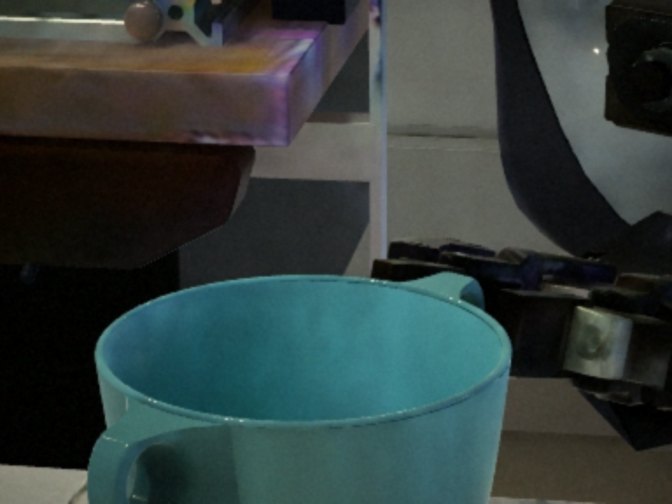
- Which of the two, the point at (x=336, y=6) or the point at (x=326, y=387), is further from the camera?
- The point at (x=336, y=6)
- what is distance of the point at (x=170, y=478) to the camera
- About 54.2 cm
- The point at (x=44, y=391) is it farther from camera than the point at (x=184, y=13)? Answer yes or no.
- Yes
- Which is the more distant of the point at (x=277, y=30) and the point at (x=55, y=410)?
- The point at (x=55, y=410)
- What distance separates the point at (x=326, y=387) from the point at (x=55, y=410)?
- About 72.5 cm
- The point at (x=336, y=6) from the point at (x=184, y=13), distance?
- About 7.2 cm
